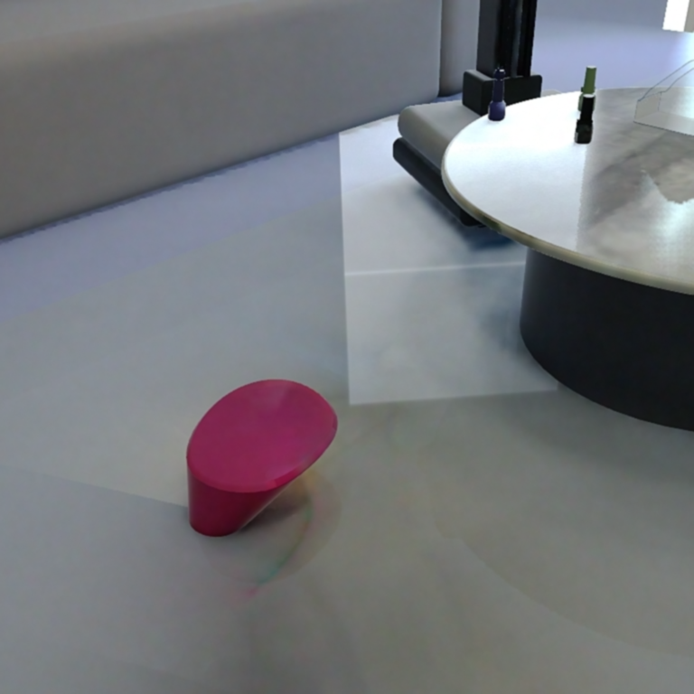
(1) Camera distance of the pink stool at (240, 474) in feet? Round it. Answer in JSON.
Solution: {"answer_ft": 3}
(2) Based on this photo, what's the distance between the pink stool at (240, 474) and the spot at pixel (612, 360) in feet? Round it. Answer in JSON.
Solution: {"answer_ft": 2}
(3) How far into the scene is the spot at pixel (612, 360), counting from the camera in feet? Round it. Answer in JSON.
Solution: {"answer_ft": 4}
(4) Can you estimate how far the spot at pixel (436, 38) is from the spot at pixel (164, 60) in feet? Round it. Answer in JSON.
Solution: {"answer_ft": 3}
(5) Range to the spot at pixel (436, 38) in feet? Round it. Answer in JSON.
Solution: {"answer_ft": 8}
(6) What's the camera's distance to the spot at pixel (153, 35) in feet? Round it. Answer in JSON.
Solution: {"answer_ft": 6}
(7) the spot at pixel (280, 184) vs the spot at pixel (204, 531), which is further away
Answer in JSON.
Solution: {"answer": "spot at pixel (280, 184)"}
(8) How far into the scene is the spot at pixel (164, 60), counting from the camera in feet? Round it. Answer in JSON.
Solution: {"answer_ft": 6}
